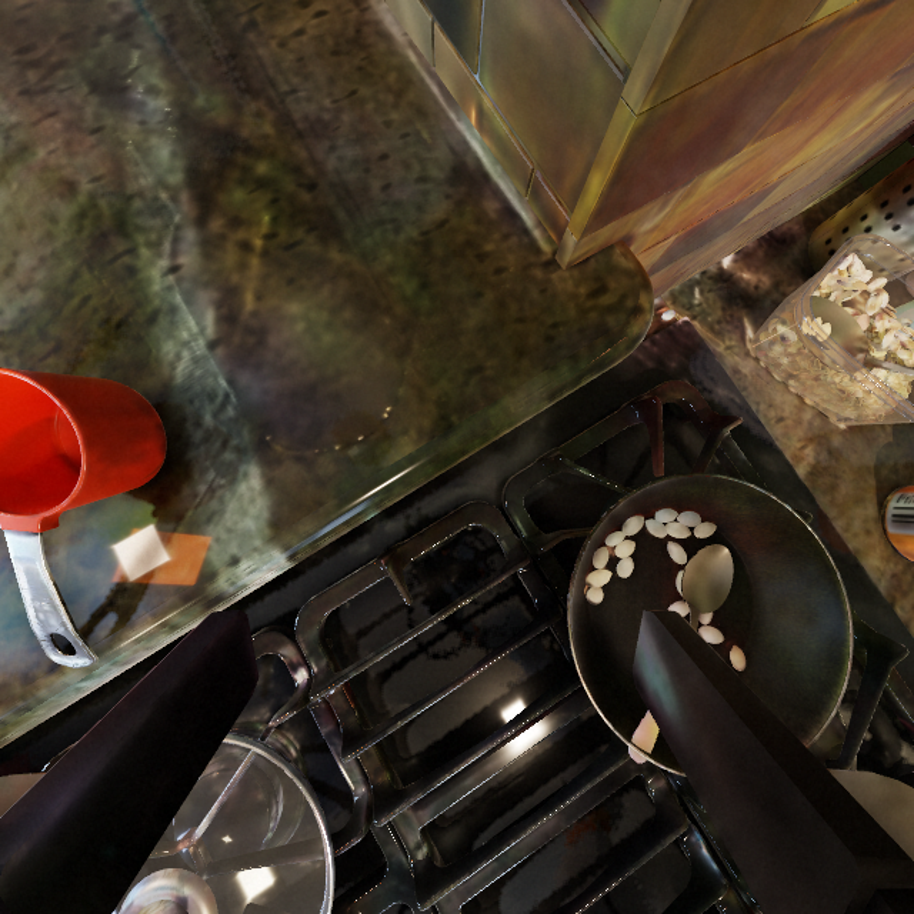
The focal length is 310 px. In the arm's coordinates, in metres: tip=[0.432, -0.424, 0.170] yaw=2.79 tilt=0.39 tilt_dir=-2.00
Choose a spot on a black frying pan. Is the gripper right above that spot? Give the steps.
Black frying pan: at (794, 621)
Going straight down, the gripper lands at: (447, 527)
Error right in the picture ≈ 0.266 m
Error up in the picture ≈ -0.067 m
Picture right, in the arm's axes = (cos(yaw), sin(yaw)) = (cos(2.79), sin(2.79)) = (-0.939, 0.344)
Picture up, in the arm's axes = (-sin(yaw), cos(yaw)) = (-0.344, -0.939)
Move = error right × picture right + error up × picture up = 0.266 × (-0.939, 0.344) + (-0.067) × (-0.344, -0.939) = (-0.227, 0.154) m
New position = tip + move = (0.432, -0.424) + (-0.227, 0.154) = (0.205, -0.270) m
Length of the move = √((-0.227)² + 0.154²) = 0.274 m
Lined up (within 0.02 m)? 0.274 ≥ 0.02, so no
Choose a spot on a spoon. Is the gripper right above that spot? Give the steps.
Spoon: at (714, 574)
Going straight down, the gripper lands at: (447, 527)
Error right in the picture ≈ 0.215 m
Error up in the picture ≈ -0.035 m
Picture right, in the arm's axes = (cos(yaw), sin(yaw)) = (cos(2.79), sin(2.79)) = (-0.939, 0.344)
Picture up, in the arm's axes = (-sin(yaw), cos(yaw)) = (-0.344, -0.939)
Move = error right × picture right + error up × picture up = 0.215 × (-0.939, 0.344) + (-0.035) × (-0.344, -0.939) = (-0.190, 0.107) m
New position = tip + move = (0.432, -0.424) + (-0.190, 0.107) = (0.242, -0.317) m
Length of the move = √((-0.190)² + 0.107²) = 0.218 m
Lined up (within 0.02 m)? 0.218 ≥ 0.02, so no
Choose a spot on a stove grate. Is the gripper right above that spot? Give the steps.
Stove grate: at (613, 774)
Going straight down, the gripper lands at: (447, 527)
Error right in the picture ≈ 0.141 m
Error up in the picture ≈ -0.206 m
Picture right, in the arm's axes = (cos(yaw), sin(yaw)) = (cos(2.79), sin(2.79)) = (-0.939, 0.344)
Picture up, in the arm's axes = (-sin(yaw), cos(yaw)) = (-0.344, -0.939)
Move = error right × picture right + error up × picture up = 0.141 × (-0.939, 0.344) + (-0.206) × (-0.344, -0.939) = (-0.062, 0.242) m
New position = tip + move = (0.432, -0.424) + (-0.062, 0.242) = (0.370, -0.182) m
Length of the move = √((-0.062)² + 0.242²) = 0.250 m
Lined up (within 0.02 m)? 0.250 ≥ 0.02, so no
